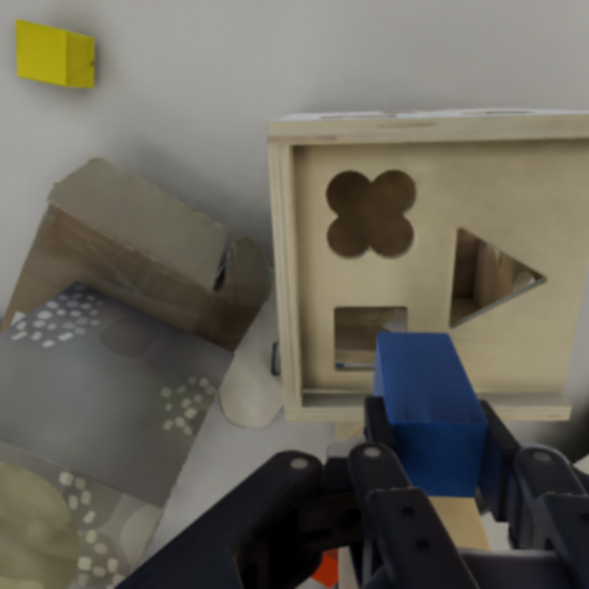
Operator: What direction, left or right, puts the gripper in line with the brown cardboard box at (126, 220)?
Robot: Left
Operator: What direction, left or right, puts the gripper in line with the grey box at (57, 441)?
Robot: Left
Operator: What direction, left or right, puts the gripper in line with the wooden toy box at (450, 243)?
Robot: Right
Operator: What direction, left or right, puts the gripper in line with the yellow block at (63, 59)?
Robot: Left
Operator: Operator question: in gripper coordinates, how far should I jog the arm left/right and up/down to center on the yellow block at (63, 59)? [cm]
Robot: Left by 18.9 centimeters, up by 15.7 centimeters
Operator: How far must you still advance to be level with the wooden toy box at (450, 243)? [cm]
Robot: 5.5 centimeters
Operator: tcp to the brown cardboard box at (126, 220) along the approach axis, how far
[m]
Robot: 0.136 meters
